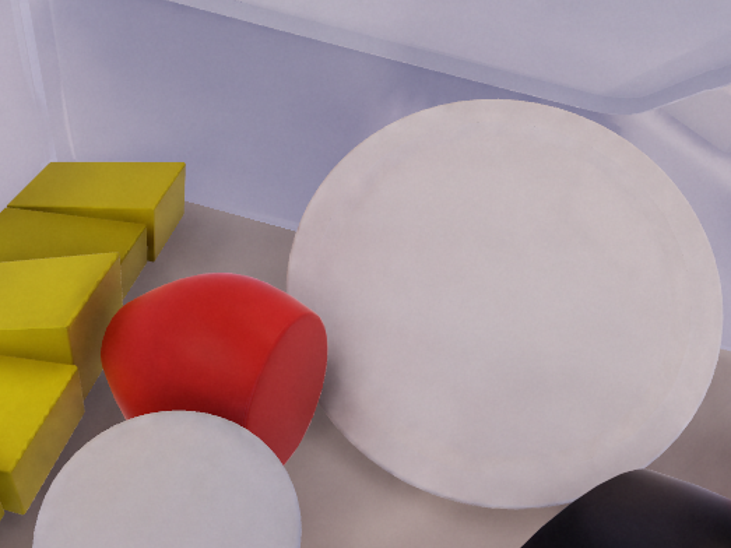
Check whether the distance from the camera to the yellow rectangular block at x=157, y=185 exceeds 360 mm.
=> no
Which one is more distant from the lens: the point at x=262, y=417 or the toy plate at x=520, y=308?
=> toy plate at x=520, y=308
Is the point at x=605, y=262 nearer to the camera than the point at x=299, y=417, or the other way round?
=> point at x=299, y=417
